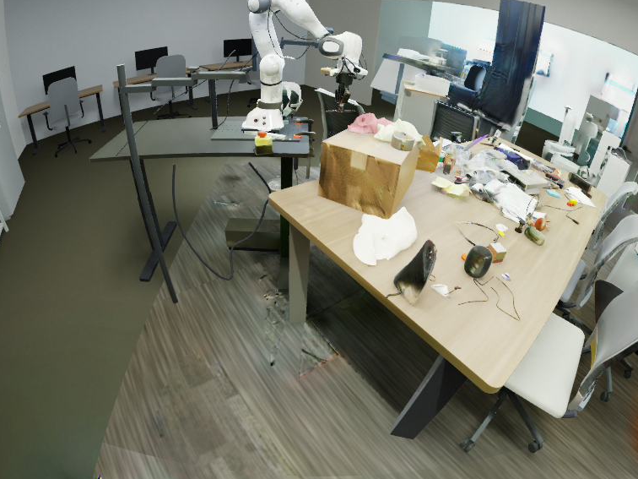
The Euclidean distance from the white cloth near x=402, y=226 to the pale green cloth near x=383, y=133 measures 0.43 meters.
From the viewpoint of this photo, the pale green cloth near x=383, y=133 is 1.34 meters away.
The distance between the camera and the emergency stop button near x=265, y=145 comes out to 1.41 meters.
